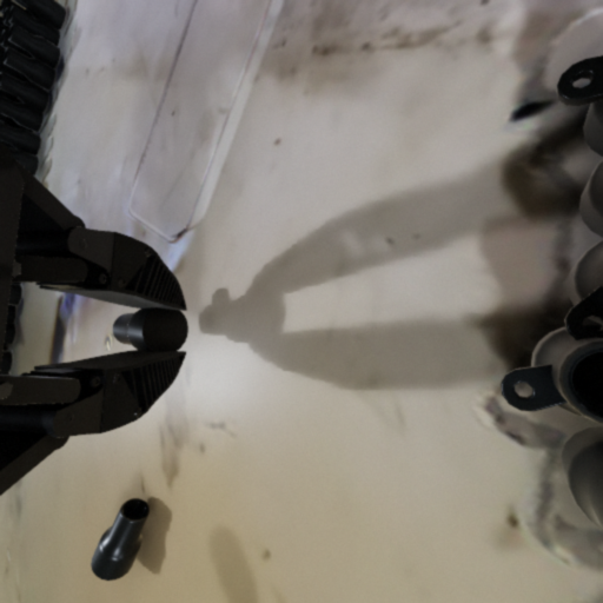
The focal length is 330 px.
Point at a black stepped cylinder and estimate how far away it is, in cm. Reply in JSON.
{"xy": [172, 336], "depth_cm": 17.5}
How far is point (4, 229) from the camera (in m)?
0.067
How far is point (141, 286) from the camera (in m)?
0.140
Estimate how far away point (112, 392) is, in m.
0.119
